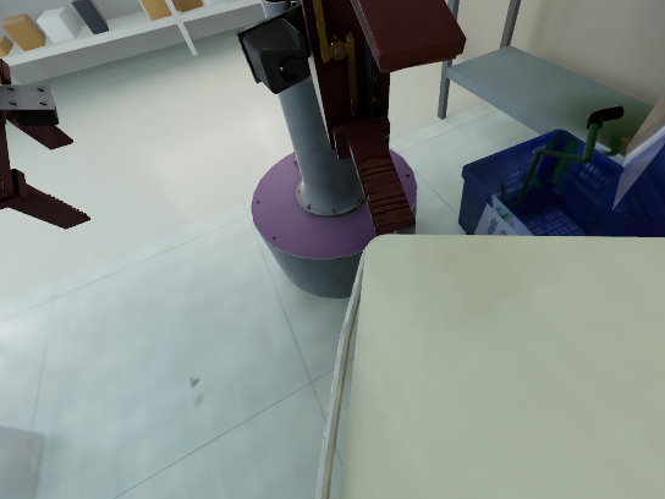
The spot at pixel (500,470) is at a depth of 83 mm.
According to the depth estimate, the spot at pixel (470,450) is 87 mm from the camera.
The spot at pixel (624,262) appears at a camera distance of 101 mm.
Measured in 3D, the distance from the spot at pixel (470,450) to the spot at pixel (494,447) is 7 mm.
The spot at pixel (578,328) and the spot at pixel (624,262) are 35 mm apart.
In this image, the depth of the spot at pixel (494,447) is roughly 85 mm.
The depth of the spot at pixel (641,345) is 88 mm.
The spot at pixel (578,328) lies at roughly 94 mm from the camera.
